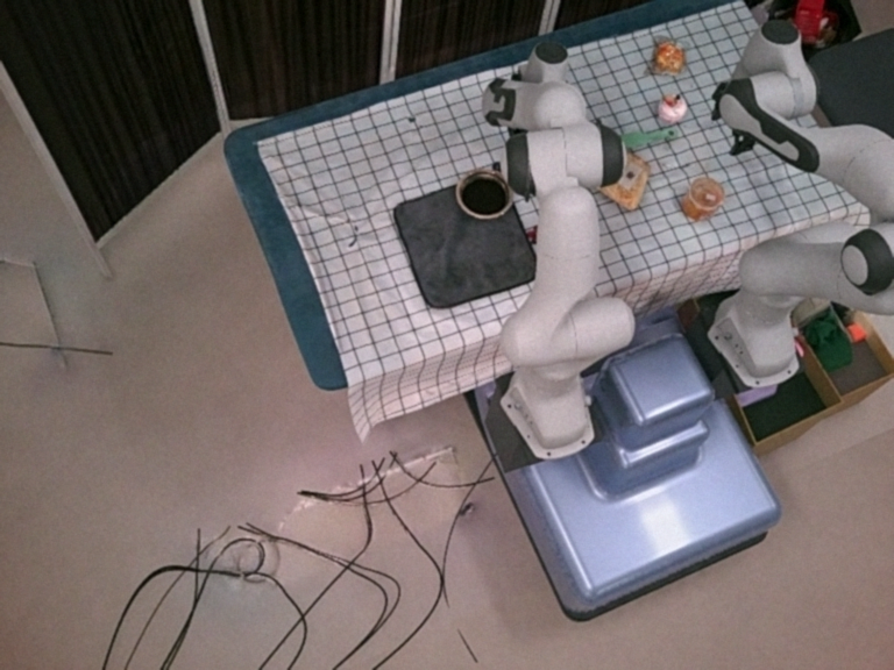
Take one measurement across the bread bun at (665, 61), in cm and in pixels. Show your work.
Actual span ≈ 9.6 cm
Edges: (664, 75), (668, 37)
Span in the image = √((668 − 664)² + (75 − 37)²) = 38 px
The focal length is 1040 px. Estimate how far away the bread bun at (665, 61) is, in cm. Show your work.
Depth = focal length × actual span / span in the image = 1040 × 9.6 / 38 = 262.7 cm
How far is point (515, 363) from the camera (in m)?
1.93
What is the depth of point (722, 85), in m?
2.13
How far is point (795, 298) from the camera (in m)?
2.12
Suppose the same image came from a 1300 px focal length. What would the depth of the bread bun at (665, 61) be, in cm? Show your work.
Depth = focal length × actual span / span in the image = 1300 × 9.6 / 38 = 328.4 cm
